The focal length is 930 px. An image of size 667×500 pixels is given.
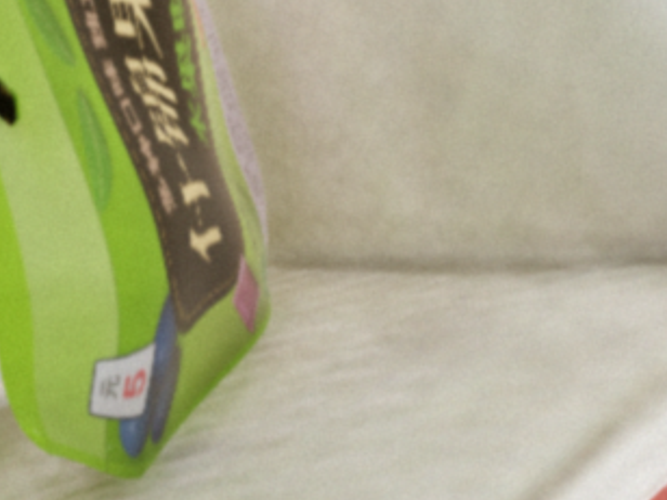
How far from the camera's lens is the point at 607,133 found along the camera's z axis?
0.574 feet

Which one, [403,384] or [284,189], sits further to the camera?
[284,189]

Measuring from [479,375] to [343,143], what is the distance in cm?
9.7

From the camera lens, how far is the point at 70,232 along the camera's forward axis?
114mm

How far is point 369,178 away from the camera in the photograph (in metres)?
0.223

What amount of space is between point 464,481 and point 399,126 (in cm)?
11.6

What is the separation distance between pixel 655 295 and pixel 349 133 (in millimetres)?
91

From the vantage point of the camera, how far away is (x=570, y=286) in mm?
175

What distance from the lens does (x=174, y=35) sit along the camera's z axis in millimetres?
161

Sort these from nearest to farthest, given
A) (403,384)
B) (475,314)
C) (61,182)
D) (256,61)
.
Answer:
(61,182)
(403,384)
(475,314)
(256,61)

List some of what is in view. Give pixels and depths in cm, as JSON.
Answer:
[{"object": "green snack packet", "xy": [144, 243], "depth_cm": 13.1}]

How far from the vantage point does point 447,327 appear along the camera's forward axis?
0.171m

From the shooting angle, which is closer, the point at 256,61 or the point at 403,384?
the point at 403,384

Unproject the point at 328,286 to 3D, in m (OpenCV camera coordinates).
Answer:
(-0.001, 0.009, 0.223)

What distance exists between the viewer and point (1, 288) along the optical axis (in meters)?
0.101

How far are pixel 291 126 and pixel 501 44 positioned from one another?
69 mm

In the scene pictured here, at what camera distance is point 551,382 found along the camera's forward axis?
0.130 meters

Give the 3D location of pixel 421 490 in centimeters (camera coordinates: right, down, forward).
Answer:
(1.0, 2.8, 11.0)
